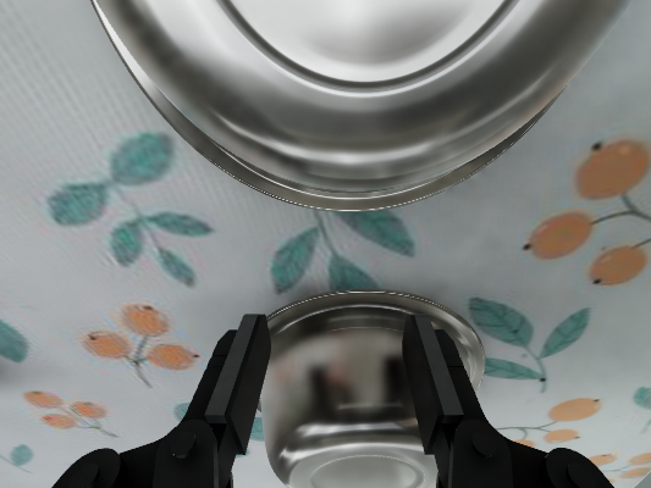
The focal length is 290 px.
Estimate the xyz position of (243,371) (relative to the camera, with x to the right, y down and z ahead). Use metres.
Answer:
(-0.023, 0.037, 0.086)

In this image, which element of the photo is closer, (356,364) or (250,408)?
(250,408)

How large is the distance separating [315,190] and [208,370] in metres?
0.065

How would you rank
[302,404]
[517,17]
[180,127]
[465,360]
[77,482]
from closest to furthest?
1. [517,17]
2. [77,482]
3. [180,127]
4. [302,404]
5. [465,360]

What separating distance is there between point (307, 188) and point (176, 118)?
0.043m

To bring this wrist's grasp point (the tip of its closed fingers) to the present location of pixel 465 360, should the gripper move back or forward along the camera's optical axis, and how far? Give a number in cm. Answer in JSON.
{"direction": "forward", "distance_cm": 3.1}

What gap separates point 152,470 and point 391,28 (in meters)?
0.100

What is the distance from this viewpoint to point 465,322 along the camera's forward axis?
13.0 cm

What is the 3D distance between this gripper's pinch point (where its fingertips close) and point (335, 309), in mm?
19

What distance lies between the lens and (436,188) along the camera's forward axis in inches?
3.78

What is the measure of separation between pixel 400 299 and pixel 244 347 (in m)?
0.065

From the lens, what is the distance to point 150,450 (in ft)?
0.241

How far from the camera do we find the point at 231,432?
0.264 ft

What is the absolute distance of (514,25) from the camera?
0.038m

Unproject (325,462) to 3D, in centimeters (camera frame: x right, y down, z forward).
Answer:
(0.0, 8.4, 11.2)

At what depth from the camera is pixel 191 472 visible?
0.213ft

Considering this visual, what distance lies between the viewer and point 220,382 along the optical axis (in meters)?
0.083

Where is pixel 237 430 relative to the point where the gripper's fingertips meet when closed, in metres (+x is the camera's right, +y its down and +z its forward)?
(-0.028, 0.016, -0.027)

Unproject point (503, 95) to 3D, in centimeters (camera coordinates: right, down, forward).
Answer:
(2.7, -2.3, 4.3)

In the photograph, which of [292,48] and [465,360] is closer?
[292,48]

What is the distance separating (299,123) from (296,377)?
0.104 m

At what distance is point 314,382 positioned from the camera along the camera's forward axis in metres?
0.114

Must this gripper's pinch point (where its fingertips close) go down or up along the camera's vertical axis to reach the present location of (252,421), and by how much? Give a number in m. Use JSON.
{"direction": "down", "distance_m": 0.021}

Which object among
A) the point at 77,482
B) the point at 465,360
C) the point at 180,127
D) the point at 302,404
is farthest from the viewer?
the point at 465,360

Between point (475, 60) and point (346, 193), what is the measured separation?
5.9 centimetres

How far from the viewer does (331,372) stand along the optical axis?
114 mm

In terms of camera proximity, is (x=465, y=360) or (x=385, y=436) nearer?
(x=385, y=436)
